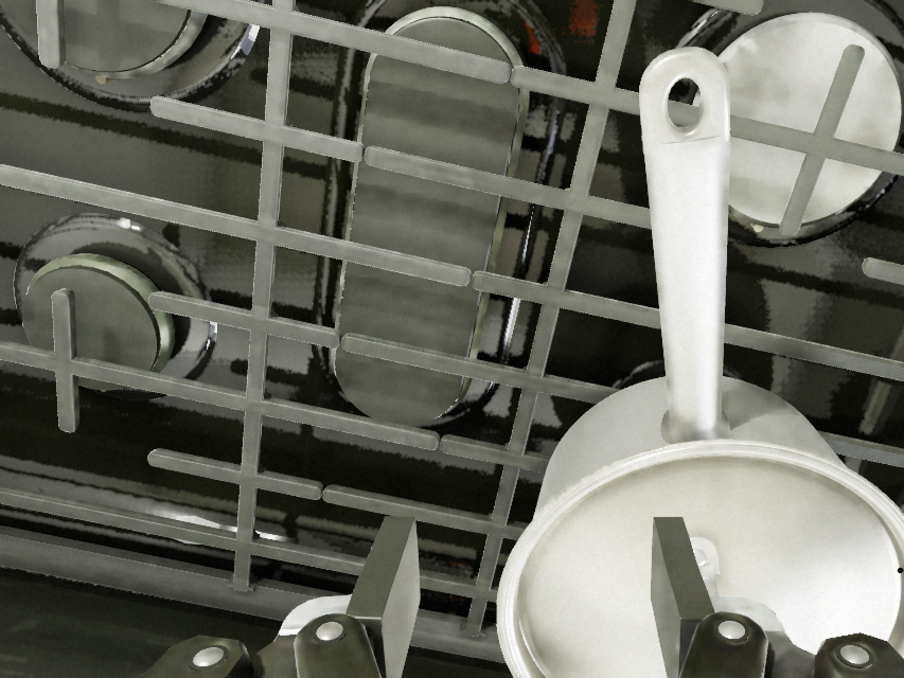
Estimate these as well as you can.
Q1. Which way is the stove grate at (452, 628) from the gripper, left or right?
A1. Pretty sure it's left.

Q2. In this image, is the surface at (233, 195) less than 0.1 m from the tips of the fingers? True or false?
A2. False

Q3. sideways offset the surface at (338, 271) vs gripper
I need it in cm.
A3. It's 11.8 cm to the left.

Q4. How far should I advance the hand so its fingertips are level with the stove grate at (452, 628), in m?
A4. 0.271 m ahead.

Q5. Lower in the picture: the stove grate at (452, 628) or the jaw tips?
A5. In the picture, the stove grate at (452, 628) appears lower than the jaw tips.

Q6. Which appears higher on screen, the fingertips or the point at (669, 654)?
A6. In the 2D image, the fingertips appear higher than the point at (669, 654).

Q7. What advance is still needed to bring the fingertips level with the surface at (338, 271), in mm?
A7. 294 mm in the pointing direction.

